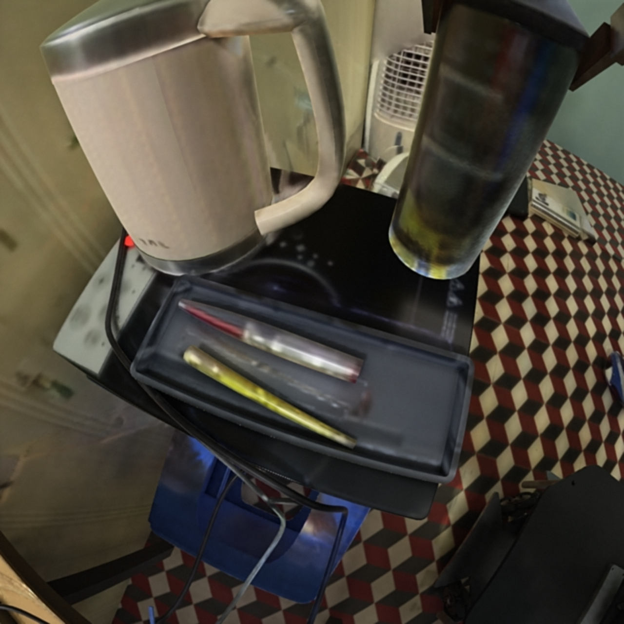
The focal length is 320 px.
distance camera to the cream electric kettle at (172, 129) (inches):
6
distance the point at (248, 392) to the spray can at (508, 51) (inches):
9
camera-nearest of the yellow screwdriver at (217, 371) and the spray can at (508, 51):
spray can
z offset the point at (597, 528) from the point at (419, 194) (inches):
9
